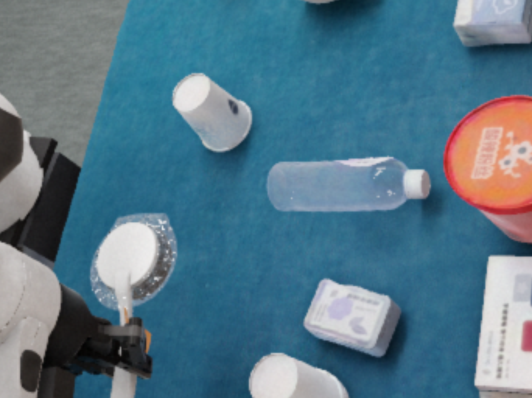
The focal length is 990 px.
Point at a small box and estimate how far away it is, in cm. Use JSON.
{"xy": [350, 316], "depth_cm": 100.6}
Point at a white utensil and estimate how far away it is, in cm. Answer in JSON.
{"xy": [120, 279], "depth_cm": 96.5}
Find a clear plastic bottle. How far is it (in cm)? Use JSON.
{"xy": [304, 182], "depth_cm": 107.8}
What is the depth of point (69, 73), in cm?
263.5
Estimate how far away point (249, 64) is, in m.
1.28
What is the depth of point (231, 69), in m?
1.29
